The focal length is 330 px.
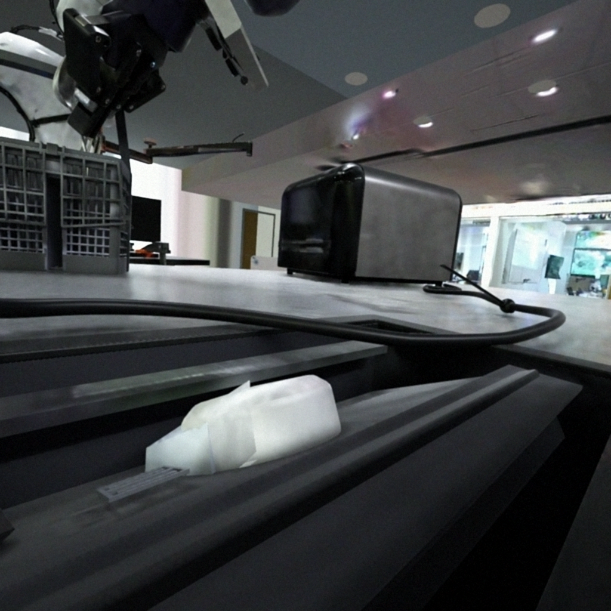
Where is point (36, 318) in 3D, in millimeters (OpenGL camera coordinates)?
(-110, -5, -133)

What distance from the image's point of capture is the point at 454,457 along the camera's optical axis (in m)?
0.064

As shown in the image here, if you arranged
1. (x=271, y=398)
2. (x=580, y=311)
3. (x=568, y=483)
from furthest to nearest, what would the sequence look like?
(x=580, y=311) → (x=568, y=483) → (x=271, y=398)

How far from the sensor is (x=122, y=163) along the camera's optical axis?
34.1 centimetres

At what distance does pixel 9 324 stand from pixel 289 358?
10.4 centimetres

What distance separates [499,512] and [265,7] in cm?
53.0

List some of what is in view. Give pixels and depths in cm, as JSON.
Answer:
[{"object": "black cable", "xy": [338, 330], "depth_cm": 12.4}, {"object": "white plug", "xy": [290, 403], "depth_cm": 7.5}]

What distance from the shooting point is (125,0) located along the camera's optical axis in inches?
11.08

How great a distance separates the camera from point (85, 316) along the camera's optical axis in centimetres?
14.4

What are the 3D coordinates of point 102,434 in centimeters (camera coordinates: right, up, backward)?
(-6.2, -3.9, -10.0)

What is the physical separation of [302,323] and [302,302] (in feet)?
0.416

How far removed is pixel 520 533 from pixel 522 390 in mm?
72

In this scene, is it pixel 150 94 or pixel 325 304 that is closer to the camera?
pixel 325 304

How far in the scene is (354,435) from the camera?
0.228 feet

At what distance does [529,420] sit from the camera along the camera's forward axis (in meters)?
0.083

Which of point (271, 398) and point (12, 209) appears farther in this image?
point (12, 209)

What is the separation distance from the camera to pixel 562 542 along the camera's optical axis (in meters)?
0.122

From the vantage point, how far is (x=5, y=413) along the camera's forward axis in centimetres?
7.4
